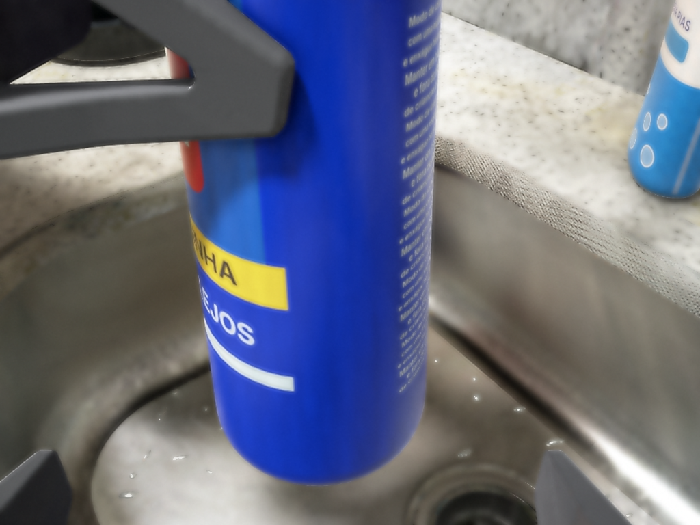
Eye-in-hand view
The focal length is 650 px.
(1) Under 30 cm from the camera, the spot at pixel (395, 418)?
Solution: Yep.
